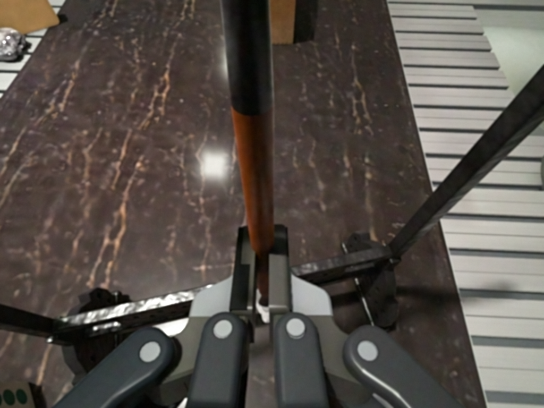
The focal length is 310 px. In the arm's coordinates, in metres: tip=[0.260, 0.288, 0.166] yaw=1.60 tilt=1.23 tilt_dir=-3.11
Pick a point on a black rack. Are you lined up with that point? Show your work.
Black rack: at (373, 273)
Where the gripper would land if lowered vertically: (267, 321)
Gap right in the image ≈ 0.089 m
Gap up in the image ≈ 0.028 m
Image right, in the arm's axes = (cos(yaw), sin(yaw)) = (cos(1.60), sin(1.60)) = (-0.029, 1.000)
Image up, in the arm's axes = (-sin(yaw), cos(yaw)) = (-1.000, -0.029)
Move = gap right × image right + gap up × image up = 0.089 × (-0.029, 1.000) + 0.028 × (-1.000, -0.029) = (-0.031, 0.088) m
Target = tip + move = (0.260, 0.288) + (-0.031, 0.088) = (0.229, 0.376) m
Distance to move = √((-0.031)² + 0.088²) = 0.093 m
Lined up (within 0.02 m)? 0.093 ≥ 0.02, so no
